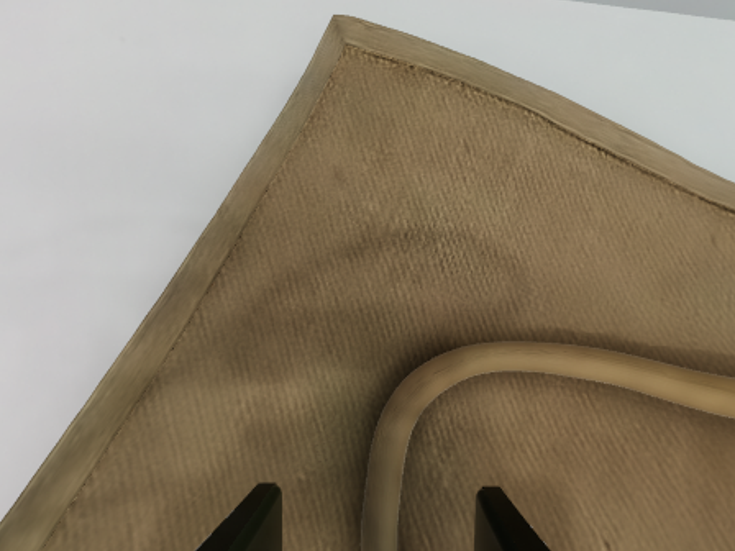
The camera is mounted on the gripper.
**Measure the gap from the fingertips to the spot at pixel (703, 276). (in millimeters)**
172 mm.

